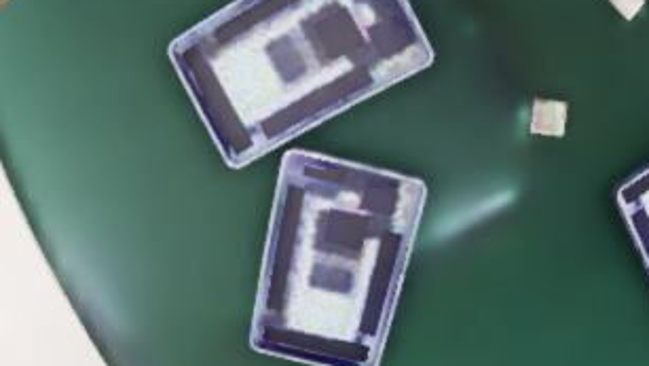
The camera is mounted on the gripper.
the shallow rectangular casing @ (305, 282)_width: 66 mm
